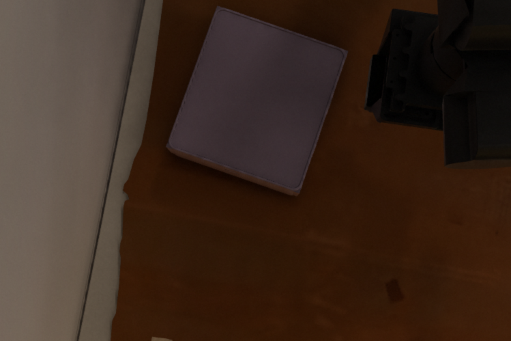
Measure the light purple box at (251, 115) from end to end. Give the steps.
Actual size ~ 15.7 cm
Edge pixels: (231, 174), (282, 28)
Size in pixels = sqrt((282 - 231)**2 + (174 - 28)**2) = 155 px
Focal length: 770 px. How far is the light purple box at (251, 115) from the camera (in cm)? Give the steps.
Depth = focal length * actual size / size in pixels = 770 * 15.7 / 155 = 78.0 cm
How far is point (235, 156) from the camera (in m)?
0.762
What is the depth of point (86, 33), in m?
0.628
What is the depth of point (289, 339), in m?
0.798
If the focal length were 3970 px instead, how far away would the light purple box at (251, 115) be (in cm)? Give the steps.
Depth = focal length * actual size / size in pixels = 3970 * 15.7 / 155 = 402.1 cm
